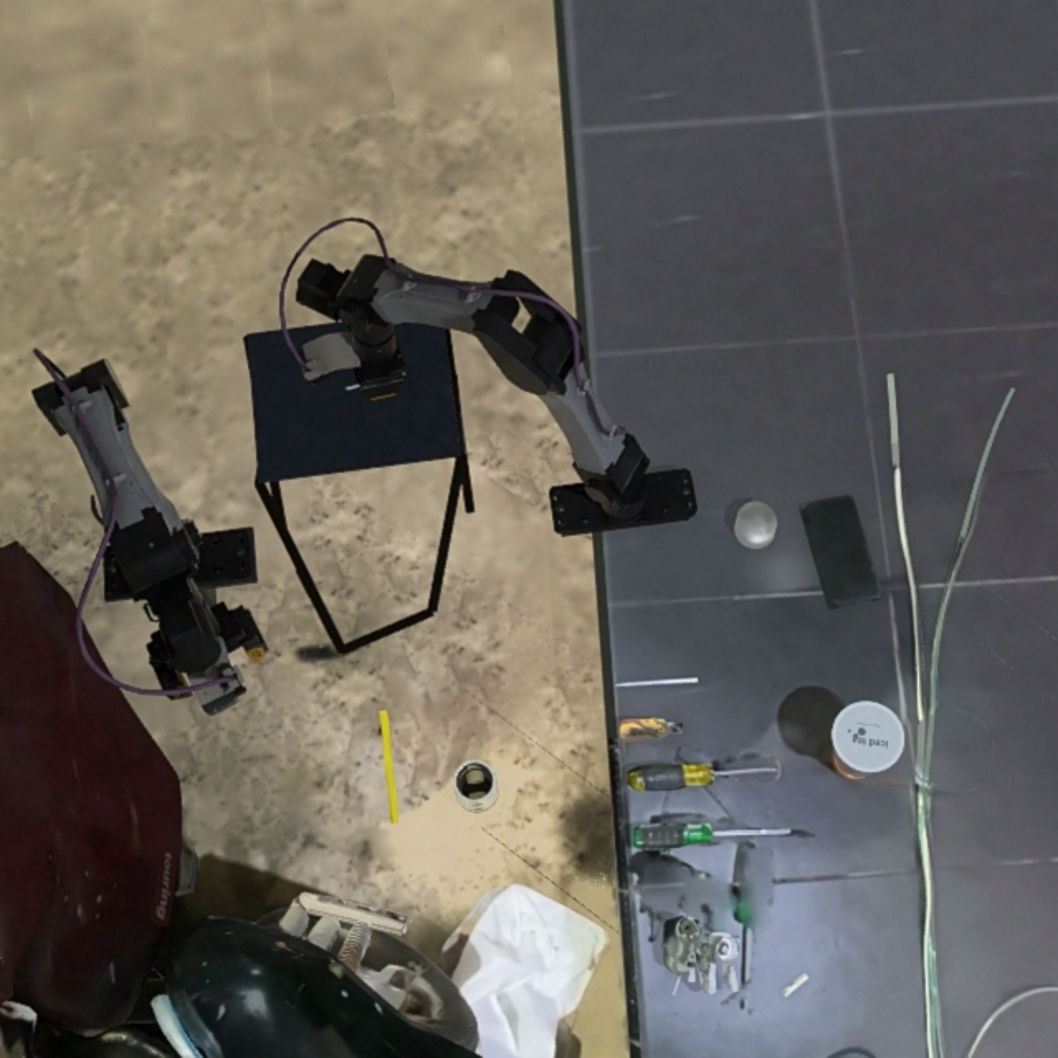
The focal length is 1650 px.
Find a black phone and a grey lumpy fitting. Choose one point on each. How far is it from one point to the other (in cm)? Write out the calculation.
Black phone: at (838, 574), depth ≈ 225.8 cm
Grey lumpy fitting: at (683, 953), depth ≈ 206.3 cm
Difference across the image ≈ 52.1 cm
Depth difference = 225.8 - 206.3 = 19.5 cm
Distance = √(difference across the image² + depth difference²) = √(52.1² + 19.5²) = 55.6 cm
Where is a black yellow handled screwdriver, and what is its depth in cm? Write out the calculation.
Location: (647, 777)
Edges: (626, 779), (776, 767)
Size in pixels = √((776 - 626)² + (779 - 767)²) = 150 px
Physical size ≈ 19.9 cm
Distance = focal length · physical size / size in pixels = 1650 · 19.9 / 150 = 218.9 cm
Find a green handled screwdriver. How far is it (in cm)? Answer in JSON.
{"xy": [657, 835], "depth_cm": 211.2}
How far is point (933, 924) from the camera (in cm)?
209.0
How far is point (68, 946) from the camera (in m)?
1.858
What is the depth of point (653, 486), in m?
2.290
